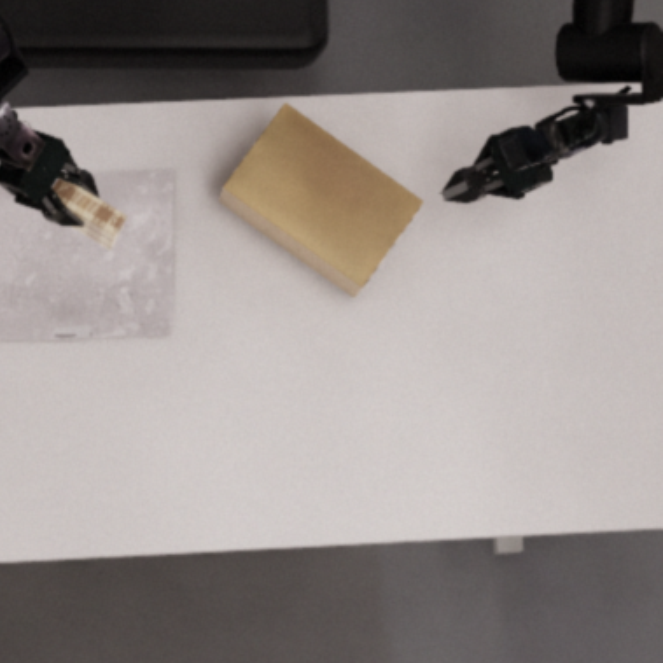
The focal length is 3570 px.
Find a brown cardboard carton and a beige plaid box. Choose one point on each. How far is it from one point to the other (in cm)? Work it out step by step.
Brown cardboard carton: at (345, 221), depth ~ 460.6 cm
Beige plaid box: at (98, 217), depth ~ 445.9 cm
Gap in the image plane ~ 31.8 cm
Depth gap = 460.6 - 445.9 = 14.7 cm
Total distance = sqrt(gap in the image plane**2 + depth gap**2) = sqrt(31.8**2 + 14.7**2) = 35.0 cm
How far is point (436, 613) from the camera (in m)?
5.44
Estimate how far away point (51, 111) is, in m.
4.71
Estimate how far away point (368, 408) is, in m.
4.68
